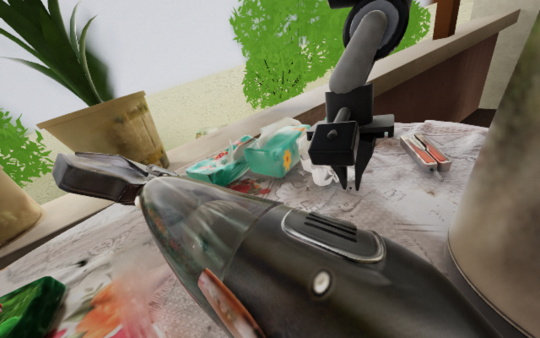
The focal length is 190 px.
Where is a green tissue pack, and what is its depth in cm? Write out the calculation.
Position in the image: (266, 155)
Endpoints: (265, 174), (283, 119)
Apparent span = √((283 - 265)² + (174 - 119)²) = 58 px
Actual span ≈ 12.1 cm
Distance from the camera = focal length × actual span / apparent span = 190 × 12.1 / 58 = 39.6 cm
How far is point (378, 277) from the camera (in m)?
0.093
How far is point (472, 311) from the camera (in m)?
0.082
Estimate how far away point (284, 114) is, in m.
0.831
